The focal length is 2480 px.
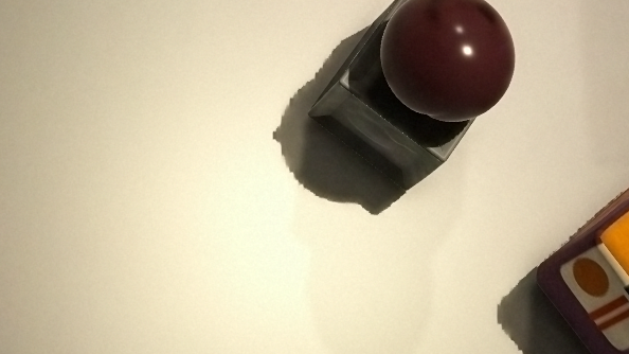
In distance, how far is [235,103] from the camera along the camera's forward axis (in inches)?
40.92

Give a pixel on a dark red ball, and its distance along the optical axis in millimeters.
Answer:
[452,59], 958 millimeters

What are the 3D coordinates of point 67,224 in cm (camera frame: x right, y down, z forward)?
(-10.0, 1.9, 100.8)

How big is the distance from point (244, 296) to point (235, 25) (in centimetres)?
11.6

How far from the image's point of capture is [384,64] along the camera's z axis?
38.46 inches

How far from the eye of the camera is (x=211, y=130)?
3.391ft

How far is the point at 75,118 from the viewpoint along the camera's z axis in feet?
3.343

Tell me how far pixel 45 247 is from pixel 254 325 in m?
0.092

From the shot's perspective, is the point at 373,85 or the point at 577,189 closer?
the point at 373,85

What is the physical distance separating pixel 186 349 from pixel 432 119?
137 mm

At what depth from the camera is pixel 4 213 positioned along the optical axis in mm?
1002

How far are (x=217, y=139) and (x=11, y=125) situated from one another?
8.6cm

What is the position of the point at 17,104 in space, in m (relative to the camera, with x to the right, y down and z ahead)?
(-0.121, -0.030, 1.014)

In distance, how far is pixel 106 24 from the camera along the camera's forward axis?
1032mm

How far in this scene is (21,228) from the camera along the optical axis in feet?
3.289

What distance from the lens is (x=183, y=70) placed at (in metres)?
1.036

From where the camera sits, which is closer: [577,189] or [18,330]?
[18,330]
